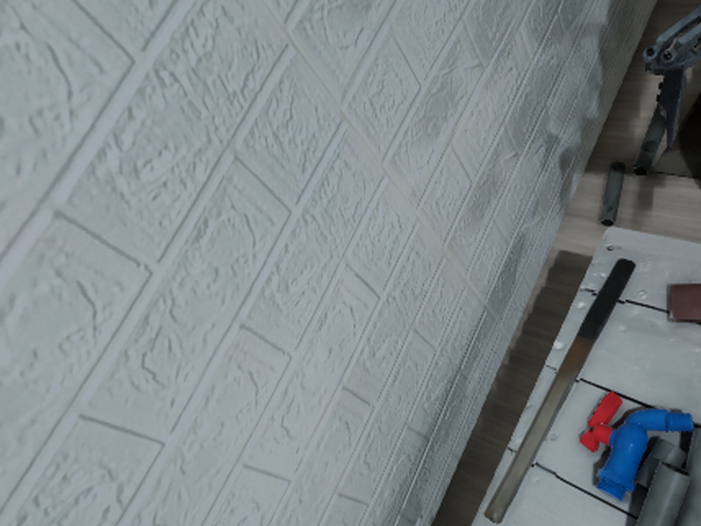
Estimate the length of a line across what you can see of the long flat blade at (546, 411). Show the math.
Physical span ≈ 27.9 cm
Endpoints: (489, 520), (627, 259)
Apparent span = √((627 − 489)² + (520 − 259)²) = 295 px
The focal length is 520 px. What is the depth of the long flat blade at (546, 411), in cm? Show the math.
Distance = focal length × physical span ÷ apparent span = 520 × 27.9 ÷ 295 = 49.2 cm
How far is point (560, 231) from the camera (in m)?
0.859
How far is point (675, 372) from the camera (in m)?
0.451
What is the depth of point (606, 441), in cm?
43.8
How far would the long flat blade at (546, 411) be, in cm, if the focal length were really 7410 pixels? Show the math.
Distance = focal length × physical span ÷ apparent span = 7410 × 27.9 ÷ 295 = 700.8 cm
